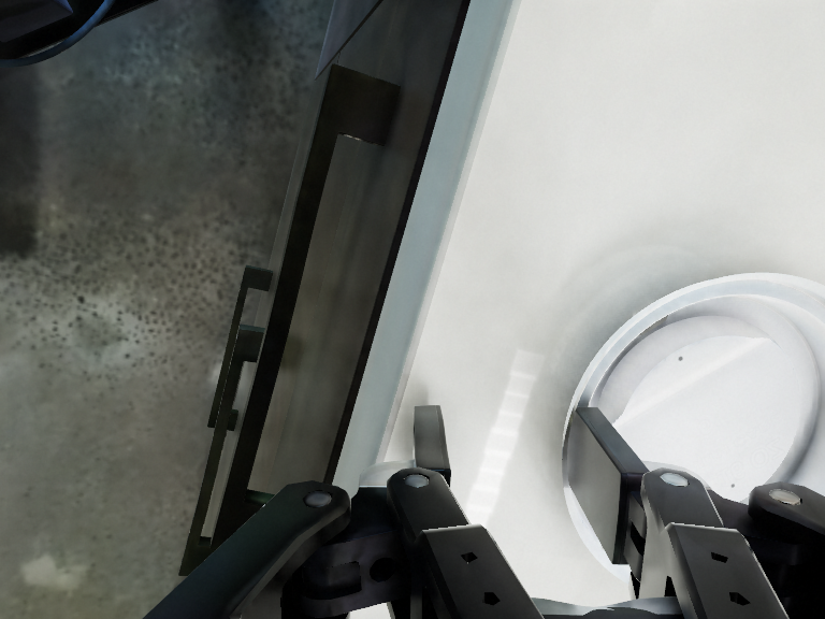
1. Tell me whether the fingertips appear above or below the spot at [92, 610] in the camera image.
Above
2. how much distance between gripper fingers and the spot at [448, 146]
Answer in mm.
~80 mm
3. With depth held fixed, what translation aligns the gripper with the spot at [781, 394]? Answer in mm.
Right by 82 mm / up by 7 mm
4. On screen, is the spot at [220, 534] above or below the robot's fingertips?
Below
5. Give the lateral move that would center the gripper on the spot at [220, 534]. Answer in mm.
Left by 108 mm
